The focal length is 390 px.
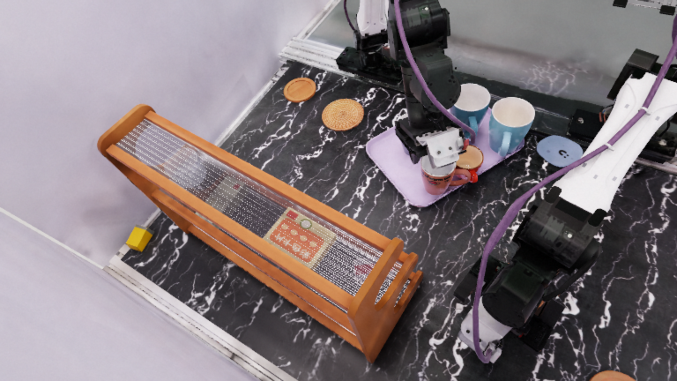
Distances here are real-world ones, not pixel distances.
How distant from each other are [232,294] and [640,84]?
2.412 ft

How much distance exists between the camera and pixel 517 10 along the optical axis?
44.35 inches

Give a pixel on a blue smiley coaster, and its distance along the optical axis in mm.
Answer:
(555, 150), 852 mm

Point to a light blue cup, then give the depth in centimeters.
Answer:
(504, 140), 77.4 centimeters

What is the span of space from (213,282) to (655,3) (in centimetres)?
134.7

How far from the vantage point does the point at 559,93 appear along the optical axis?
94.1 centimetres

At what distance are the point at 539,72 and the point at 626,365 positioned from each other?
26.88 inches

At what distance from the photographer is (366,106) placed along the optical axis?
1.007 metres

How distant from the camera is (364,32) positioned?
35.78 inches

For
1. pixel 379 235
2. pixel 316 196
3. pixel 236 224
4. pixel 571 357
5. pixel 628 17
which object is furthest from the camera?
pixel 628 17

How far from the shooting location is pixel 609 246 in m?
0.727

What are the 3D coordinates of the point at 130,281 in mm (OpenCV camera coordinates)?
(-456, 201, 856)

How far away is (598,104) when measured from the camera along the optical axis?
0.906m

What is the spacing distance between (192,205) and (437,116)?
1.242 ft

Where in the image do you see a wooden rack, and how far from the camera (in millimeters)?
[313,262], 475 millimeters

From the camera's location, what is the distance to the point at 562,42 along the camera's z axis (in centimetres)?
103.0

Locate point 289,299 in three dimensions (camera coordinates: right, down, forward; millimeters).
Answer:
(-93, 207, 740)

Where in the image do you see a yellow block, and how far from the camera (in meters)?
(141, 234), 0.864 meters

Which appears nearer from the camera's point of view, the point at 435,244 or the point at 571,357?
the point at 571,357

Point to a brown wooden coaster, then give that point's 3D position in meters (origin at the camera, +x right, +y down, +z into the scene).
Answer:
[299,86], at (-0.108, -0.286, 1.074)

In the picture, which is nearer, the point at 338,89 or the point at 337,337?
the point at 337,337

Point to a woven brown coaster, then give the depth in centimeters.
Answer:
(340,120), 98.4 centimeters

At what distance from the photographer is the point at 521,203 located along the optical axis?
46.0 centimetres
